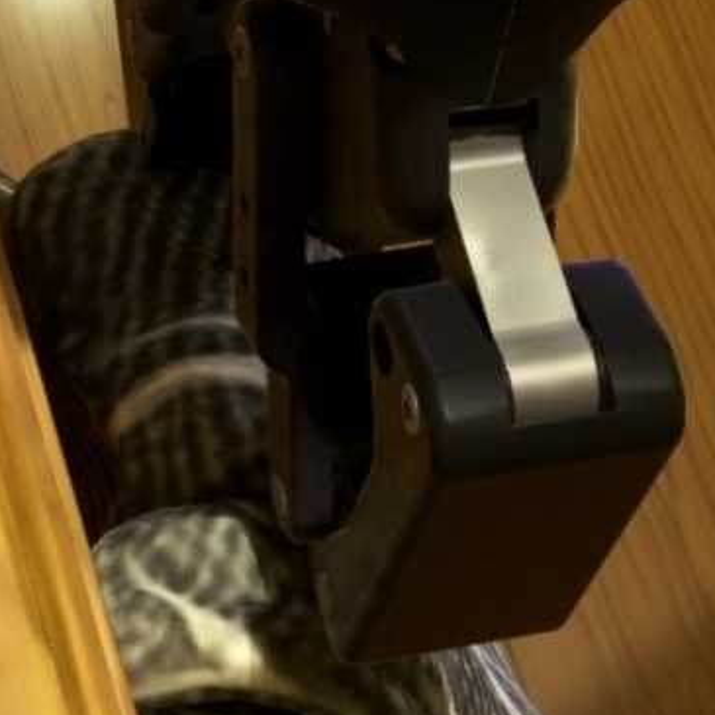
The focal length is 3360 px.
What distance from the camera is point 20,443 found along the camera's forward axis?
0.36 m

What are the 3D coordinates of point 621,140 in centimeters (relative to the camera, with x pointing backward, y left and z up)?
(-150.5, -11.8, 9.7)

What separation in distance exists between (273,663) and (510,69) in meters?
0.09

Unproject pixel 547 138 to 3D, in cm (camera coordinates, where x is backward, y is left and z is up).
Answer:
(-34.1, -1.9, 2.2)

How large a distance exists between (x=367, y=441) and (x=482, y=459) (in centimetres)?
6.2

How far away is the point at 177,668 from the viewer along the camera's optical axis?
0.40 meters

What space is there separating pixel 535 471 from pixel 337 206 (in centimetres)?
4.2

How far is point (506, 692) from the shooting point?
464 mm

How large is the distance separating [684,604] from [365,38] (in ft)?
3.43

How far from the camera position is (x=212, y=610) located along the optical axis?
1.300ft

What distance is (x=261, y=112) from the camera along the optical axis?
0.36 metres

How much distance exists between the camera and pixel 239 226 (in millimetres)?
372

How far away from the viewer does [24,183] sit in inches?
17.47

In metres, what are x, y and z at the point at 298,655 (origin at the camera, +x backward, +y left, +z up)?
(-0.395, 0.007, -0.035)

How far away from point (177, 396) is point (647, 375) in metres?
0.09

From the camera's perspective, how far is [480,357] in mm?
331

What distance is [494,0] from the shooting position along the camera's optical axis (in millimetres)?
325
